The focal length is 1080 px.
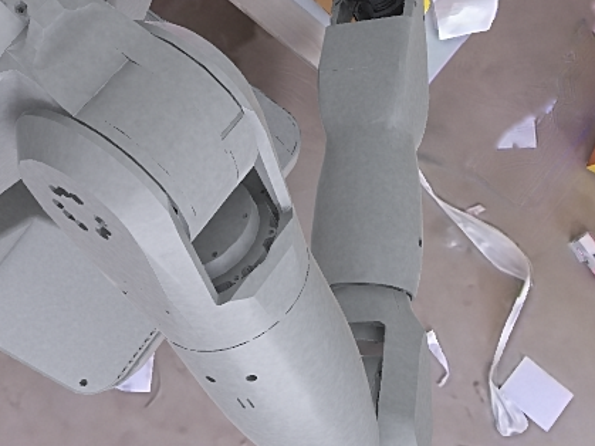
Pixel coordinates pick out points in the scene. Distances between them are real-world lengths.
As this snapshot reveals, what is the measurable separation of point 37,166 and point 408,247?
457 millimetres

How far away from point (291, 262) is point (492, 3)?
0.844m

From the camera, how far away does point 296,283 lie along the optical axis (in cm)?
70.3

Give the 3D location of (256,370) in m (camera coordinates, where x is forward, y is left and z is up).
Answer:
(0.723, 0.026, -0.096)

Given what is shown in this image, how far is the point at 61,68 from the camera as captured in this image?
1.907 feet

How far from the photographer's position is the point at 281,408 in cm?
75.8

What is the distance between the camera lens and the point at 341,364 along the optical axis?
77.5 centimetres

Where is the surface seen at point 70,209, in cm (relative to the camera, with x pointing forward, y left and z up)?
(62.5, 12.9, 0.8)

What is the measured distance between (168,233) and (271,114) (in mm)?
1050

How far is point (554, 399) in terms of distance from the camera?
1873 millimetres

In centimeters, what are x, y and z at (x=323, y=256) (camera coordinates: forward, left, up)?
(98.7, -2.4, -3.0)

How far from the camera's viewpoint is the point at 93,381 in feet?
4.919

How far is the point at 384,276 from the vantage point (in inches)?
38.02

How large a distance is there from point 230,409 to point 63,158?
26.3 cm

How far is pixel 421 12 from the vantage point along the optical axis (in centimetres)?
108.7

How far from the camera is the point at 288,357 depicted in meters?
0.726

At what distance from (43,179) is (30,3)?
3.89 inches
